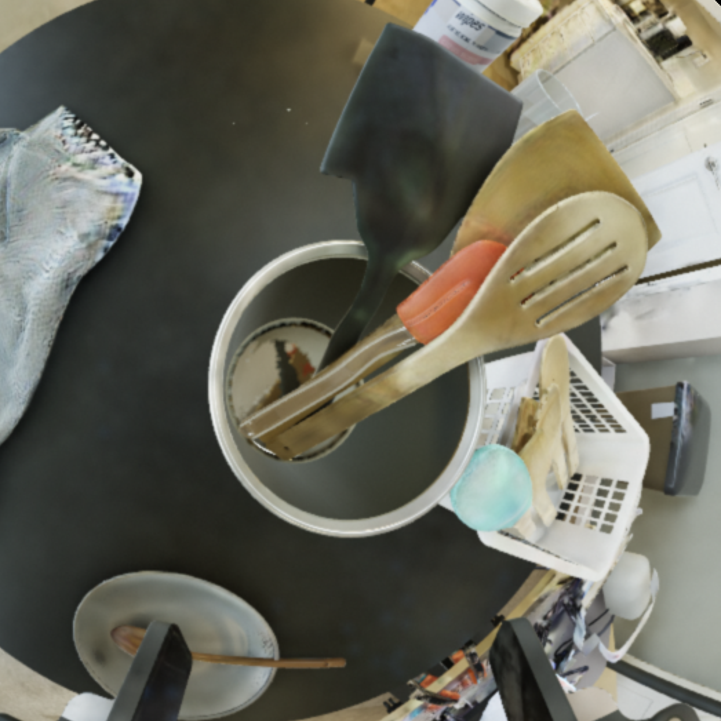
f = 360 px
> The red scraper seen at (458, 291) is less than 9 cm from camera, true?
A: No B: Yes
A
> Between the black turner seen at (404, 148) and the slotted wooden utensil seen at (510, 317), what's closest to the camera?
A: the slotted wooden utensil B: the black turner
B
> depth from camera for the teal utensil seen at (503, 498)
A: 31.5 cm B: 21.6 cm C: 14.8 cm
B
